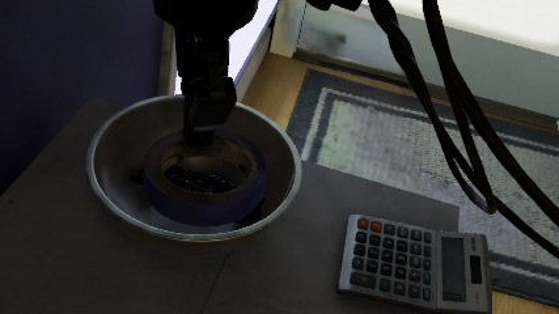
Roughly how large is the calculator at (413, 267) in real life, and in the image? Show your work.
Physical size ≈ 14.4 cm
Endpoints: (341, 256), (490, 280)
Apparent size = √((490 - 341)² + (280 - 256)²) = 151 px
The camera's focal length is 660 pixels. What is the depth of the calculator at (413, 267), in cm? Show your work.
Distance = focal length · physical size / apparent size = 660 · 14.4 / 151 = 62.9 cm
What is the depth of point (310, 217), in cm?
68.9
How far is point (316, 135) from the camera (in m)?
1.995
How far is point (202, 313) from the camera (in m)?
0.572
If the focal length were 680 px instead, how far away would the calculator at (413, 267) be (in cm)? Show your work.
Distance = focal length · physical size / apparent size = 680 · 14.4 / 151 = 64.8 cm
